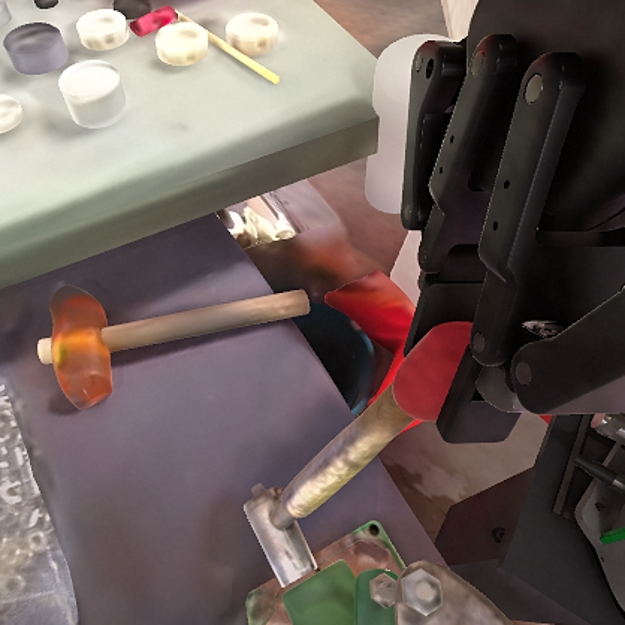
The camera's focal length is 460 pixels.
How wide does the hand have to open to take the short white cylinder at pixel <102, 82> (inches)? Roughly is fine. Leave out the unit.
2
Depth reading at the short white cylinder at pixel <102, 82> (inches)? Roughly is fine. Leave out the unit.
17
Need depth of the orange mallet from the camera. In inches, please. Roughly is fine. Leave out the unit.
19
